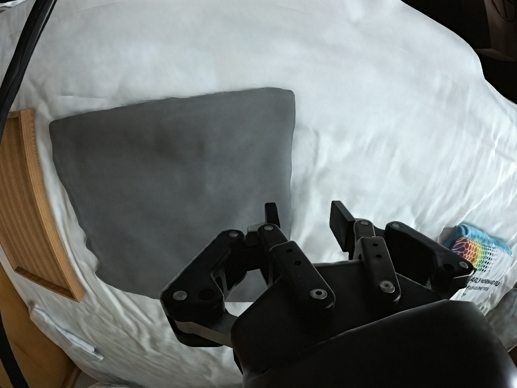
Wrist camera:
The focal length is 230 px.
Input: The distance from the gripper fingertips to the wooden tray wall at x=29, y=154 is what? Reply in plain English.
Output: Measured from the fingertips, the wooden tray wall at x=29, y=154 is 370 millimeters away.
Input: The distance from the gripper fingertips to the spot at pixel x=410, y=52 is what? Reply in plain English.
Output: Measured from the fingertips, the spot at pixel x=410, y=52 is 217 millimeters away.
Input: The distance from the gripper fingertips to the spot at pixel x=131, y=215 is what? Reply in plain English.
Output: Measured from the fingertips, the spot at pixel x=131, y=215 is 219 millimeters away.
